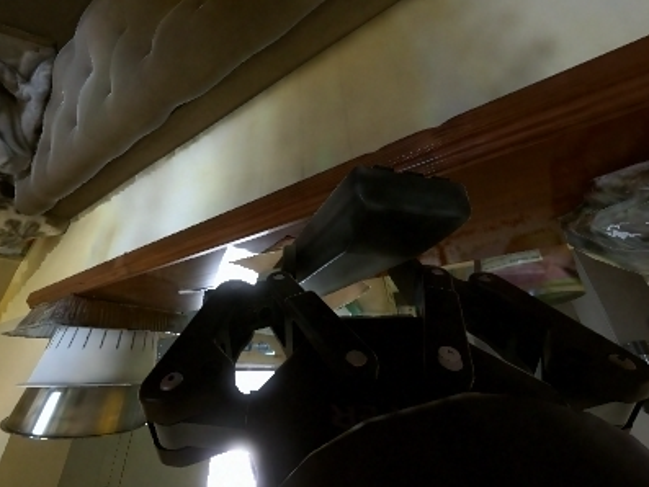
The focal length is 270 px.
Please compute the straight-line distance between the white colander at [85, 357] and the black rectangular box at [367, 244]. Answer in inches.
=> My estimate is 26.1 inches.
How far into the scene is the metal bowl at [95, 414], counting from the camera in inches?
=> Around 19.3 inches.
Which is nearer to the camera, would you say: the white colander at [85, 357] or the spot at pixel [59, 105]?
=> Closer: the white colander at [85, 357]
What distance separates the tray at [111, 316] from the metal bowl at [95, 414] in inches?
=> I get 6.8 inches.
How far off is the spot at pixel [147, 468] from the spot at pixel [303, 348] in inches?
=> Straight line: 60.9 inches.
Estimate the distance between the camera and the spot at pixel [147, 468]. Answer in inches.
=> Close to 44.4 inches.
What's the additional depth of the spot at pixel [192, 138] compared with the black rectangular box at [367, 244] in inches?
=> The spot at pixel [192, 138] sits 20.6 inches further back.
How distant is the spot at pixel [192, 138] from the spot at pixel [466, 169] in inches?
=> ~25.4 inches
